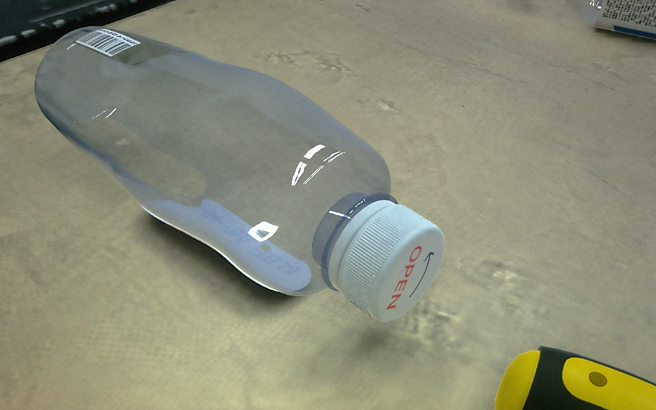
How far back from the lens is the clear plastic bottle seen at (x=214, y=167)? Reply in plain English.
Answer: Looks like 209 millimetres.
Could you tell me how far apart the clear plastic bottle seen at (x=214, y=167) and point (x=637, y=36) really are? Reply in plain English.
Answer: Approximately 387 millimetres.
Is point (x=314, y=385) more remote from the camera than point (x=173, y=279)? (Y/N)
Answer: N
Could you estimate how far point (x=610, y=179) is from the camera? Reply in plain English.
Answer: Roughly 320 millimetres from the viewpoint.
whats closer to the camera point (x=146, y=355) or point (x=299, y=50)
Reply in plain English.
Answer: Point (x=146, y=355) is closest.
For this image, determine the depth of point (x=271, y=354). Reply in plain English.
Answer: I'd estimate 210 millimetres.
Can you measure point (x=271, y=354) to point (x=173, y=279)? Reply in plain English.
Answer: Best guess: 45 millimetres.
